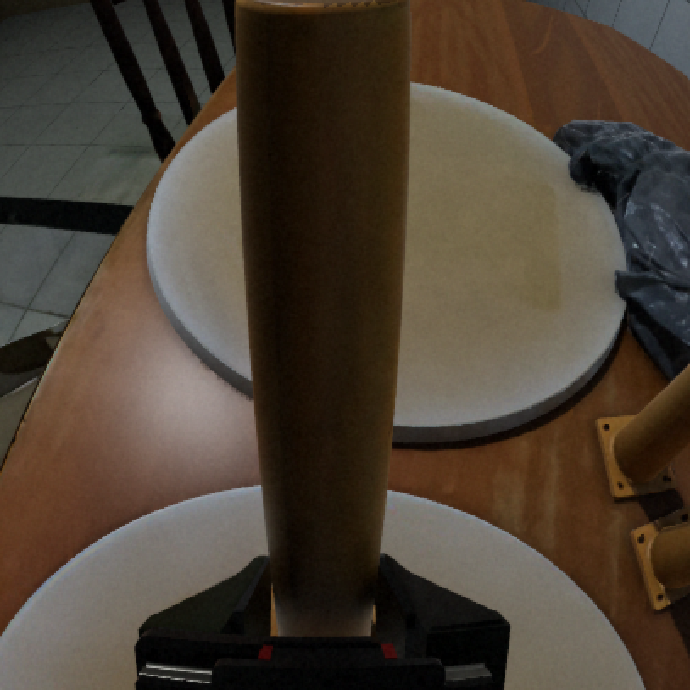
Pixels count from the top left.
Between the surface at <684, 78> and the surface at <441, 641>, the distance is 1055 mm.
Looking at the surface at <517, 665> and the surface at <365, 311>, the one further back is the surface at <517, 665>.
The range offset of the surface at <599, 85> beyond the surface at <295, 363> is 535 mm.
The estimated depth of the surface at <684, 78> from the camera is 714 mm.
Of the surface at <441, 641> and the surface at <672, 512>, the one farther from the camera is the surface at <672, 512>.
